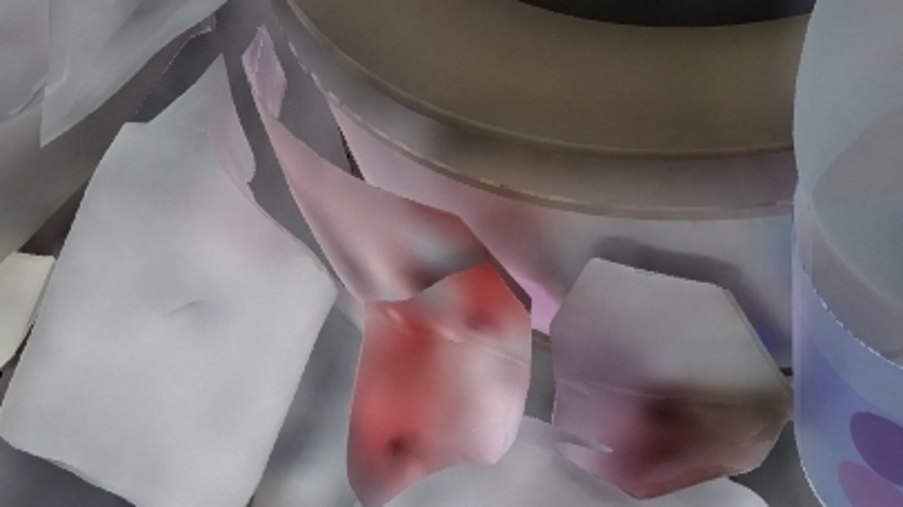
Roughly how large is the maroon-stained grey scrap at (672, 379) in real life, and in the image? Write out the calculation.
Physical size ≈ 4.3 cm
Edge pixels: (554, 379), (786, 379)
Size in pixels = 786 − 554 = 232 px
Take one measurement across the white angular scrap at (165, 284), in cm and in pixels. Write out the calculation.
Physical size ≈ 5.5 cm
Edge pixels: (64, 243), (313, 346)
Size in pixels = √((313 − 64)² + (346 − 243)²) = 269 px
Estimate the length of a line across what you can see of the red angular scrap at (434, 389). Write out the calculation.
Physical size ≈ 3.2 cm
Edge pixels: (354, 389), (528, 389)
Size in pixels = 528 − 354 = 174 px
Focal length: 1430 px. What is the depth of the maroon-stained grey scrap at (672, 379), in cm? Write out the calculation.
Depth = focal length × physical size ÷ size in pixels = 1430 × 4.3 ÷ 232 = 26.5 cm
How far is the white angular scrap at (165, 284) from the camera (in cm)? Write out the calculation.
Depth = focal length × physical size ÷ size in pixels = 1430 × 5.5 ÷ 269 = 29.2 cm
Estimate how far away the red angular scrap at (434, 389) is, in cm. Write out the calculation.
Depth = focal length × physical size ÷ size in pixels = 1430 × 3.2 ÷ 174 = 26.3 cm
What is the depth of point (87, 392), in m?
0.269
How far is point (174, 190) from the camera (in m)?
0.283
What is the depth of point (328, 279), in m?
0.277
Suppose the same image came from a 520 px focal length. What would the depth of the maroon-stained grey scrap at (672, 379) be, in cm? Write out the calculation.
Depth = focal length × physical size ÷ size in pixels = 520 × 4.3 ÷ 232 = 9.6 cm
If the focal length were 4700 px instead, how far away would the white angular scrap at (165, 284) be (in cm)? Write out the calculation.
Depth = focal length × physical size ÷ size in pixels = 4700 × 5.5 ÷ 269 = 96.1 cm
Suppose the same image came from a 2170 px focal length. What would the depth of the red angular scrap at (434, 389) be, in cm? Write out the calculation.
Depth = focal length × physical size ÷ size in pixels = 2170 × 3.2 ÷ 174 = 39.9 cm
